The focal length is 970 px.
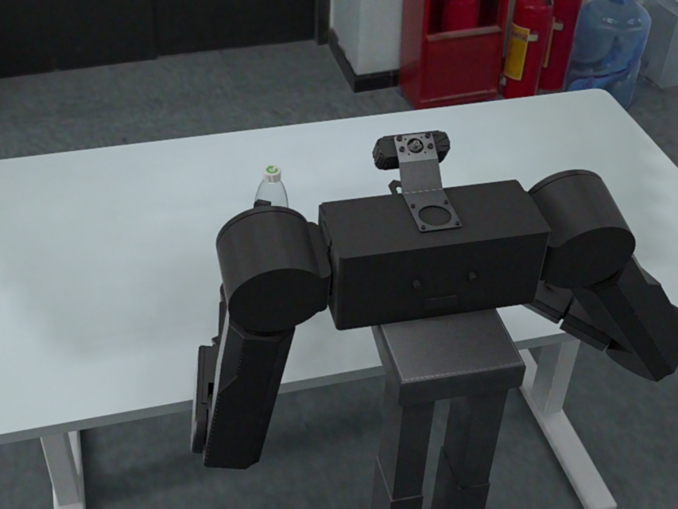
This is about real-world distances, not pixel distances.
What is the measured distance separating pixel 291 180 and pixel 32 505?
0.980 m

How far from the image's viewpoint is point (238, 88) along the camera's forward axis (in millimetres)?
3689

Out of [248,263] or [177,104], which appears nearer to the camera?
[248,263]

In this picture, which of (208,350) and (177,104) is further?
(177,104)

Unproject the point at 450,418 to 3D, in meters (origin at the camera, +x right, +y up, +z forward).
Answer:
(0.149, -0.221, 1.310)

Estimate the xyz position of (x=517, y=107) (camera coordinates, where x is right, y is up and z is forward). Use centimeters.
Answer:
(41.9, 34.5, 229.7)

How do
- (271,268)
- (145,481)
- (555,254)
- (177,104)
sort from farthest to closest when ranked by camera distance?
(177,104) > (145,481) > (555,254) > (271,268)

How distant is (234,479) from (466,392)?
4.198ft

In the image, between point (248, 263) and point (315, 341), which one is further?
point (315, 341)

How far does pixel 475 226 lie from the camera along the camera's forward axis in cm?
116.5

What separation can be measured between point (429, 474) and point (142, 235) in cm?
94.8

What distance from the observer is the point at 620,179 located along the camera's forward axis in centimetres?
208.9

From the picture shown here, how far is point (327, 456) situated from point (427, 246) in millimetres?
1354

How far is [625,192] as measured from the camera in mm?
2053

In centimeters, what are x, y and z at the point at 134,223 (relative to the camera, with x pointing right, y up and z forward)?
(-40.6, 6.2, 192.0)

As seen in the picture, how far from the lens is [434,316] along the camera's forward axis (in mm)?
1209

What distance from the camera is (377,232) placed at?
1150mm

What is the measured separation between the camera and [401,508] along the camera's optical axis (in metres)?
1.304

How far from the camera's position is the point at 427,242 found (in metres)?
1.138

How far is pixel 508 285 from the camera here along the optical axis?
1206mm

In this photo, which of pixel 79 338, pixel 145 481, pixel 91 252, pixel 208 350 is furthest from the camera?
pixel 145 481

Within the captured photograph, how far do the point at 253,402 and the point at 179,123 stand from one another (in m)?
2.329

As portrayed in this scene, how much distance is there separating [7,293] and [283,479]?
2.872 ft
